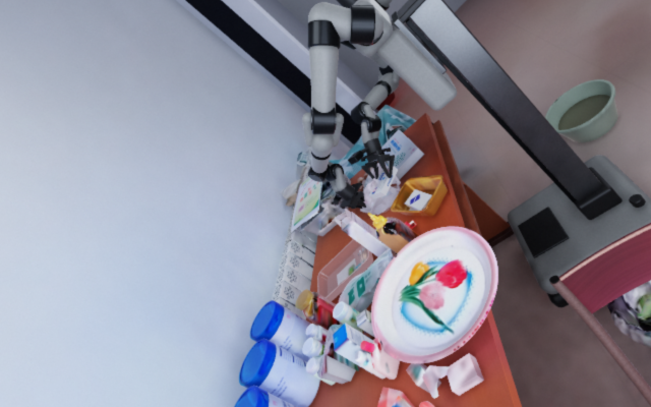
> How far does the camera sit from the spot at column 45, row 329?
The spot at column 45, row 329 lies at roughly 39.0 in from the camera.
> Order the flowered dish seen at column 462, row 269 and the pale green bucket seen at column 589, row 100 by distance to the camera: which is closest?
Checking the flowered dish seen at column 462, row 269 against the pale green bucket seen at column 589, row 100, the one with less depth is the flowered dish.
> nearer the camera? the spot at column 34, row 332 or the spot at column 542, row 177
Weighing the spot at column 34, row 332 against the spot at column 542, row 177 for camera distance, the nearer is the spot at column 34, row 332.
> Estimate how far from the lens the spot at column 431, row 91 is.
The spot at column 431, row 91 has a depth from the camera of 46.2 in.
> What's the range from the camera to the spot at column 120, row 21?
The spot at column 120, row 21 lies at roughly 81.2 in from the camera.
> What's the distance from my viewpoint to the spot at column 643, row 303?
From where the picture was taken, the spot at column 643, row 303 is about 44.4 in away.
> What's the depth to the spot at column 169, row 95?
The spot at column 169, row 95 has a depth from the camera of 76.9 in.
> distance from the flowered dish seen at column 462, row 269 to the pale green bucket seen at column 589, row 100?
The Euclidean distance from the flowered dish seen at column 462, row 269 to the pale green bucket seen at column 589, row 100 measures 63.8 in.
